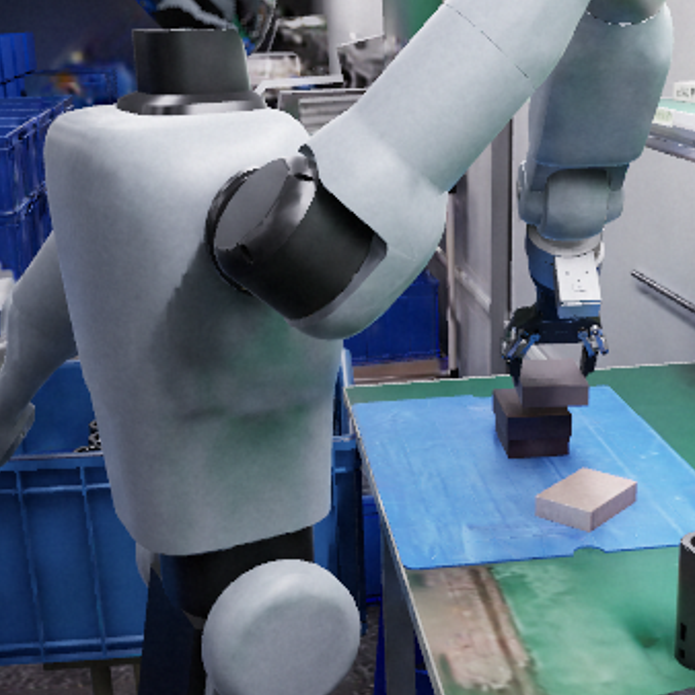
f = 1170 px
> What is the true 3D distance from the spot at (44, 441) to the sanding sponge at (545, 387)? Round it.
approximately 96 cm
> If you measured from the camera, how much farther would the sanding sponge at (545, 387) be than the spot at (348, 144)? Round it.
approximately 48 cm
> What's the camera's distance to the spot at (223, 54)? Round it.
approximately 96 cm
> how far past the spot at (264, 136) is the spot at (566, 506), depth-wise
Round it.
approximately 27 cm
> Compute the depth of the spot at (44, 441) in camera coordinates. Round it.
approximately 192 cm
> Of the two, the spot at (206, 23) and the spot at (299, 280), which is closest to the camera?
the spot at (299, 280)
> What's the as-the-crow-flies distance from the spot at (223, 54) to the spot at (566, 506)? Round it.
approximately 56 cm
